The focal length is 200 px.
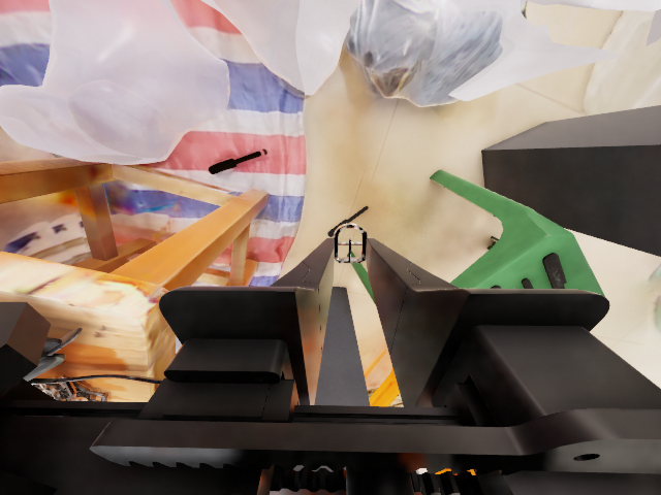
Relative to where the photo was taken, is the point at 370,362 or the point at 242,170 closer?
the point at 242,170

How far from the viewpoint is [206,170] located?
1.432 ft

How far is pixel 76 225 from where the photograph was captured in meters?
0.43

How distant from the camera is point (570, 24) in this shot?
37.3 cm

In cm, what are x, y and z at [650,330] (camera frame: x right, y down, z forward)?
(124.3, 32.3, 76.6)

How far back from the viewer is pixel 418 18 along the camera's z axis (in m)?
0.24

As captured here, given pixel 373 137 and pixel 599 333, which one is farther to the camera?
pixel 599 333

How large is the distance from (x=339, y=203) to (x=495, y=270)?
33.6 cm

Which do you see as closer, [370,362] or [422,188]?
[422,188]

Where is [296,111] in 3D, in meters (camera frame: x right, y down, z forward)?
(-0.069, -0.279, 0.405)

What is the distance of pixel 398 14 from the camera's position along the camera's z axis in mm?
249

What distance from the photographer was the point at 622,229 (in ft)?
0.91

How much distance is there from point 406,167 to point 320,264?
0.47 metres

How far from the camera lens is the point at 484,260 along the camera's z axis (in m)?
0.28

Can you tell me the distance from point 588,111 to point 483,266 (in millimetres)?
477

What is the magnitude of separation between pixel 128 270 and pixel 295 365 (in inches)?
7.29

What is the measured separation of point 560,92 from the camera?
0.42m
